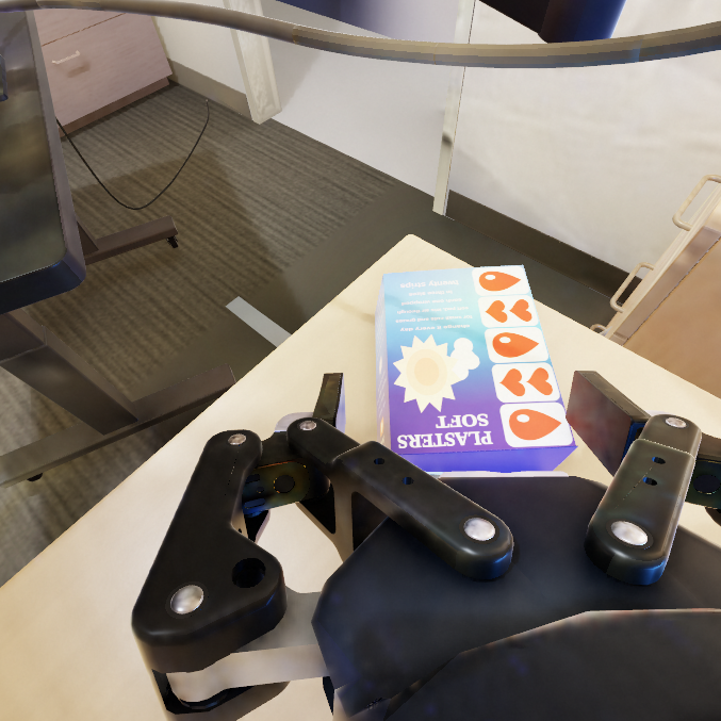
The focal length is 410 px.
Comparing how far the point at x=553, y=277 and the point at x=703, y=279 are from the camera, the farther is the point at x=553, y=277.
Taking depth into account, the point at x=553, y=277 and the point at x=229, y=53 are 1480 millimeters apart.
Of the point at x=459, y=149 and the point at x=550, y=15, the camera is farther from the point at x=459, y=149.
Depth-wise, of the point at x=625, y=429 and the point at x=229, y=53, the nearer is the point at x=625, y=429.
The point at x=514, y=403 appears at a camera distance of 176 millimeters.
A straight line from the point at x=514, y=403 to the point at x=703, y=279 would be 377 millimeters long.
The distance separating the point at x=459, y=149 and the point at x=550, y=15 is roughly 1233 millimeters.
